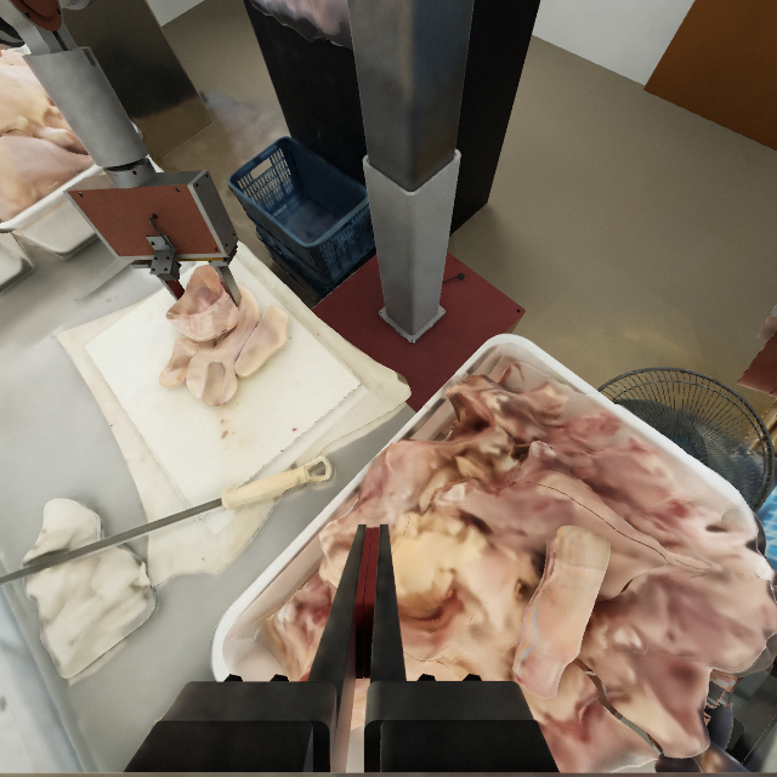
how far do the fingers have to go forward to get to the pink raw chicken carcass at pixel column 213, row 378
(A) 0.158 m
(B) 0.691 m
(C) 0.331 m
C
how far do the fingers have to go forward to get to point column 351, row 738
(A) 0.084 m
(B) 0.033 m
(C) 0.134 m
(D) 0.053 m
C
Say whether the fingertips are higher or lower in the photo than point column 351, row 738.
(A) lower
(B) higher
B
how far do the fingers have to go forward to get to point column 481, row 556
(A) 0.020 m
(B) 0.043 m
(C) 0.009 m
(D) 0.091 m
D
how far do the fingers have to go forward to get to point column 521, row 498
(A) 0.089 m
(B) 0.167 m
A
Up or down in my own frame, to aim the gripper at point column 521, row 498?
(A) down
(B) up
A
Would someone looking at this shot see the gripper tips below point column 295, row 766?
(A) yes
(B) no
B
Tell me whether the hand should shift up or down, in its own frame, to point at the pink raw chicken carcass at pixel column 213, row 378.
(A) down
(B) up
B
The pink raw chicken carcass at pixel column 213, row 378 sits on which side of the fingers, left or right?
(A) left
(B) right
A
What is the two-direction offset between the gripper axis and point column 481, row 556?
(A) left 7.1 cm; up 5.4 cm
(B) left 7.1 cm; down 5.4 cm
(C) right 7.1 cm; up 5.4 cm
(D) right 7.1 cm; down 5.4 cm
D
